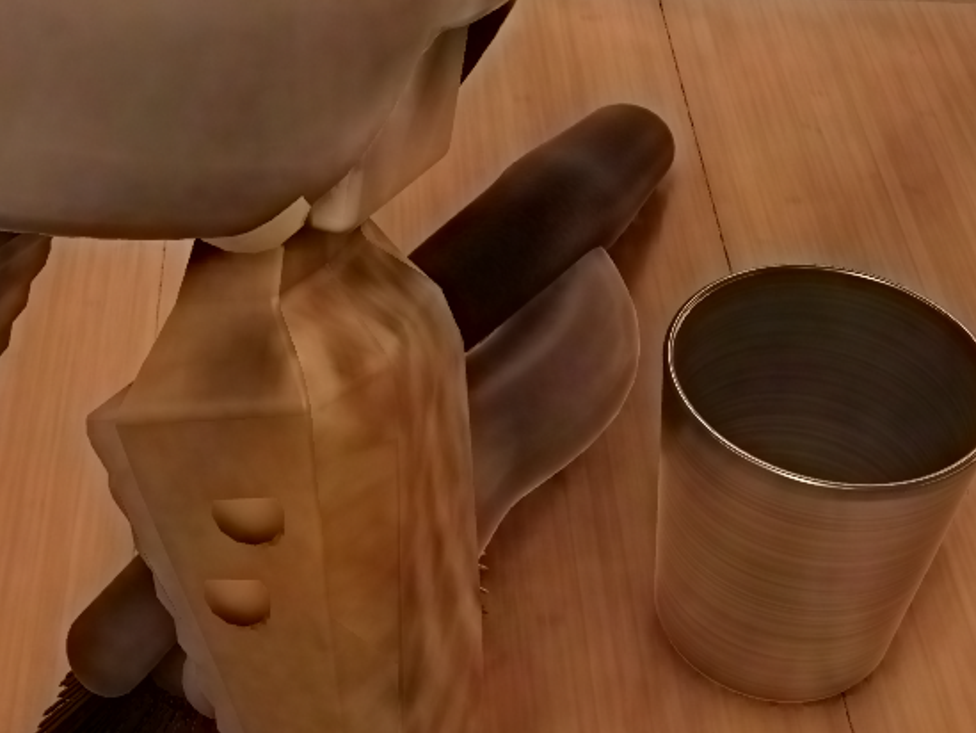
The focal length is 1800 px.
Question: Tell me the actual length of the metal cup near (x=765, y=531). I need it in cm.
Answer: About 9.0 centimetres

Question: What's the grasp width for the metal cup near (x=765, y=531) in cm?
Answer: About 6.0 centimetres

